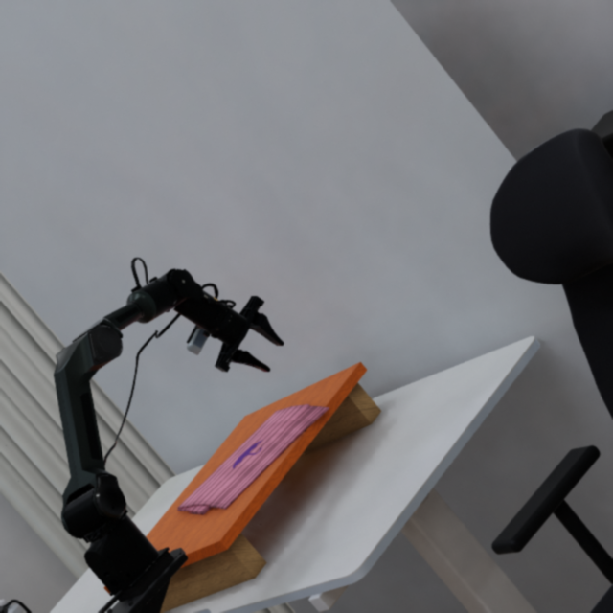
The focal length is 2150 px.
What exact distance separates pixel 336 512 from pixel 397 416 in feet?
0.966

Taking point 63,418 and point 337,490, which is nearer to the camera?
point 63,418

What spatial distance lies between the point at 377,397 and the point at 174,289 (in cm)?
56.4

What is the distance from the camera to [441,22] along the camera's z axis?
370.5 centimetres

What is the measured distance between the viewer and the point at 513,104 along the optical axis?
12.242 ft

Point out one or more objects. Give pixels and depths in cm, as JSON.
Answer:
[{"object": "tea towel", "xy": [236, 475], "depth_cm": 384.6}]

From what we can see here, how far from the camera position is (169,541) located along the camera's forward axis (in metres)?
3.840

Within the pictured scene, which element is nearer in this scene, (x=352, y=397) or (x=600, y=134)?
(x=600, y=134)

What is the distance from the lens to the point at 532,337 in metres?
3.724

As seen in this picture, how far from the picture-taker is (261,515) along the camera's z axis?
395.3 centimetres

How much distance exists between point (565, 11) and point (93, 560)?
1175 mm

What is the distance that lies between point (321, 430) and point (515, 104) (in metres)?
0.738

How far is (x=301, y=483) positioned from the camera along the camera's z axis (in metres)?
3.953

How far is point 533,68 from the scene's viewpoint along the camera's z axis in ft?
11.979

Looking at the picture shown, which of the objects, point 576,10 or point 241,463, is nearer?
point 576,10

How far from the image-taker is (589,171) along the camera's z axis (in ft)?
10.244

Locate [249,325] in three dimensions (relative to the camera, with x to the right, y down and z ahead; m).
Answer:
(-0.100, 0.033, 3.774)

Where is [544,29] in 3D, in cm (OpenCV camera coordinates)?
(39.6, -46.1, 358.2)
